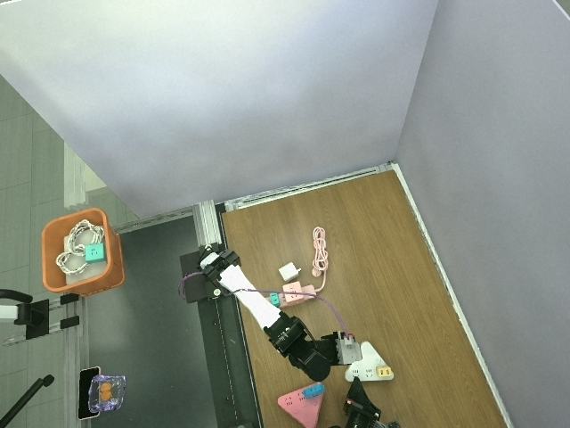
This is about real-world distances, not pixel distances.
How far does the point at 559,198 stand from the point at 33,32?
1.12m

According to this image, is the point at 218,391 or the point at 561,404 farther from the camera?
the point at 218,391

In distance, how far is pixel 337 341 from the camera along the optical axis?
1015mm

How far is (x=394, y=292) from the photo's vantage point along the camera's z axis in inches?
55.44

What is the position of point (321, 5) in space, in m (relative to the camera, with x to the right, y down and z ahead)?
(0.087, -0.491, 0.961)

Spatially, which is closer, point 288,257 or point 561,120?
point 561,120

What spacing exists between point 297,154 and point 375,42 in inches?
19.64

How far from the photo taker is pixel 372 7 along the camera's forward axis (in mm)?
997

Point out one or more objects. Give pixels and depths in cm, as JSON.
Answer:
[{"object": "teal socket", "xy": [95, 255], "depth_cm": 137.1}, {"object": "phone", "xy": [85, 376], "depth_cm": 135.7}, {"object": "pink cord", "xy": [318, 271], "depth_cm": 144.6}, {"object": "white plug adapter", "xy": [289, 268], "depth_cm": 144.7}, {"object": "snack", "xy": [110, 395], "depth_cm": 130.7}, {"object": "pink triangular power strip", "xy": [308, 409], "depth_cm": 123.4}]

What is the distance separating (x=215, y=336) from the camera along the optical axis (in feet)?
4.55

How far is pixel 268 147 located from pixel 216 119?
0.24 m

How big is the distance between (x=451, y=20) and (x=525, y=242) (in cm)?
55.3

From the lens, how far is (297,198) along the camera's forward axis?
62.97 inches

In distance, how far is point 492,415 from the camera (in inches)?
48.12

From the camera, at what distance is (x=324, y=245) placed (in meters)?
1.48

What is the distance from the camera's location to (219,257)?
1106 millimetres

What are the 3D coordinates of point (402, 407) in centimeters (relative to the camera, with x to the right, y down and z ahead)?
(36.0, 59.5, 125.2)

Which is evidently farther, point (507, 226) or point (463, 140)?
point (463, 140)
